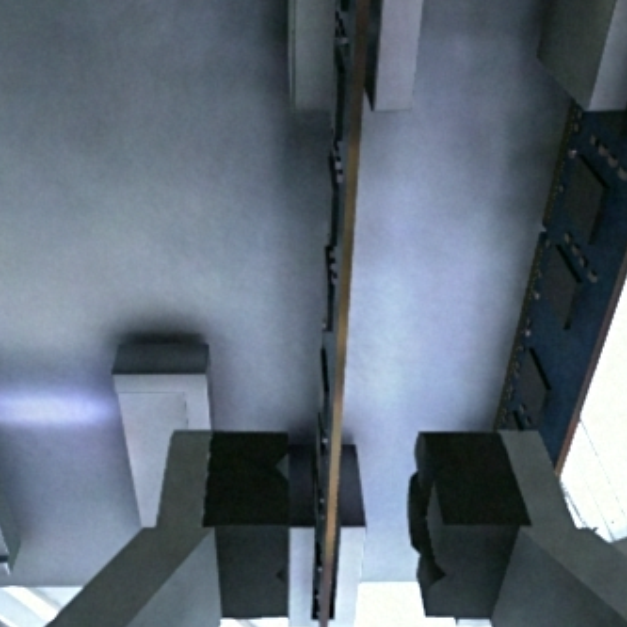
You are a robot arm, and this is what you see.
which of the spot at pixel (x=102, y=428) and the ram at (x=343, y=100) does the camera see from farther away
the spot at pixel (x=102, y=428)
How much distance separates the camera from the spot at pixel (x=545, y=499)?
approximately 8.3 centimeters
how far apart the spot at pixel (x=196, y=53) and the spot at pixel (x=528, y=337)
approximately 7.3 centimeters
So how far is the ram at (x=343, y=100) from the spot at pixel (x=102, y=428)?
approximately 8.8 centimeters
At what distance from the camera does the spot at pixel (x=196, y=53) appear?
approximately 11.1 centimeters
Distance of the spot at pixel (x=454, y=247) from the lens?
approximately 13.0 centimeters
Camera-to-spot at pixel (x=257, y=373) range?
approximately 14.4 centimeters
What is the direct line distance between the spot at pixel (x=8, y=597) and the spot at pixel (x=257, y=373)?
approximately 10.8 centimeters
